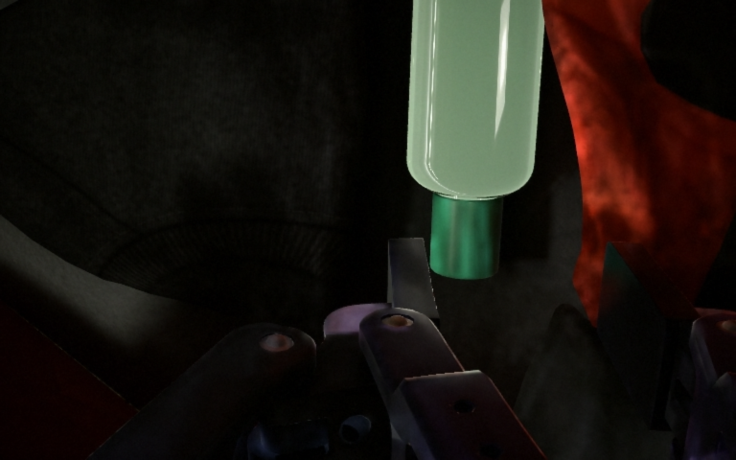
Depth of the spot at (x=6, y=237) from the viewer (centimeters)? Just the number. 32.4
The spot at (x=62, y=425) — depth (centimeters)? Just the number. 31.0
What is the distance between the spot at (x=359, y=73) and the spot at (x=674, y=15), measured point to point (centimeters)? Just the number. 9.4
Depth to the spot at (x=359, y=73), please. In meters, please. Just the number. 0.252
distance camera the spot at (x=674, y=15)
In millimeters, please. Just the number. 197
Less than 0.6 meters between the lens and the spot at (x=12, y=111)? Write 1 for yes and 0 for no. 1
